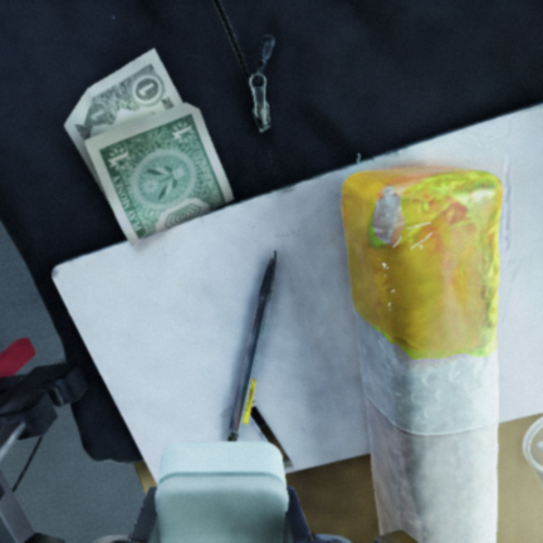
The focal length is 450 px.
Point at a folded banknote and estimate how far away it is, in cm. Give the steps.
Position in the image: (152, 170)
Endpoints: (108, 75), (188, 219)
Size in pixels = sqrt((188 - 108)^2 + (219 - 75)^2) = 165 px
Physical size ≈ 8.9 cm
Distance = focal length * physical size / size in pixels = 450 * 8.9 / 165 = 24.3 cm
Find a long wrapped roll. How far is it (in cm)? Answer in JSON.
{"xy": [450, 429], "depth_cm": 22.9}
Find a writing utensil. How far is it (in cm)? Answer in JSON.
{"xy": [239, 417], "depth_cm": 29.9}
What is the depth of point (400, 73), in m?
0.240
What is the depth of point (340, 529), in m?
0.373
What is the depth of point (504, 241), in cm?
25.9
